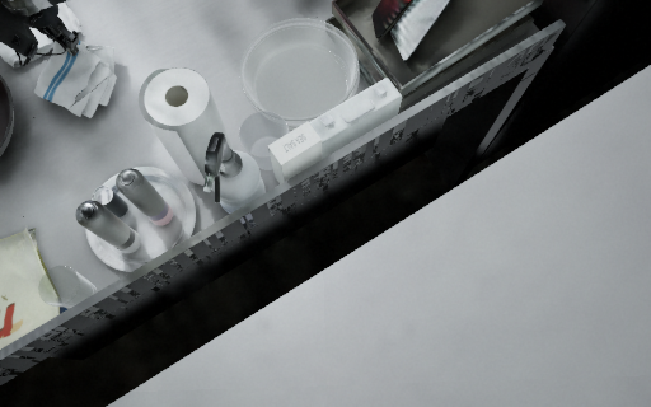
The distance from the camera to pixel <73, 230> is 47.1 inches.
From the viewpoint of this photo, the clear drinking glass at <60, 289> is 43.7 inches away.
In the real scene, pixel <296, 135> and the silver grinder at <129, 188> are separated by 12.5 inches, point to point.
